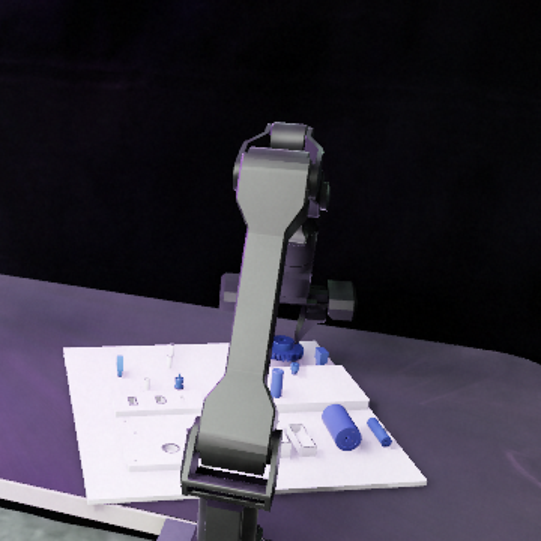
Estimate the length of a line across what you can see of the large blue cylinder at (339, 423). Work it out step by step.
Actual size ~ 6.4 cm
Endpoints: (328, 405), (354, 449)
Size in the image = sqrt((354 - 328)**2 + (449 - 405)**2) = 51 px
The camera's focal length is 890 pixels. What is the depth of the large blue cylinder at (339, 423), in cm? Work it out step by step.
Depth = focal length * actual size / size in the image = 890 * 6.4 / 51 = 111.7 cm
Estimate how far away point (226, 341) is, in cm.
136.6
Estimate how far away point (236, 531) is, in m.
0.825
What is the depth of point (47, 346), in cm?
132.6
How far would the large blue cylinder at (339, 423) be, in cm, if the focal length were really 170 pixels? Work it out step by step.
Depth = focal length * actual size / size in the image = 170 * 6.4 / 51 = 21.3 cm
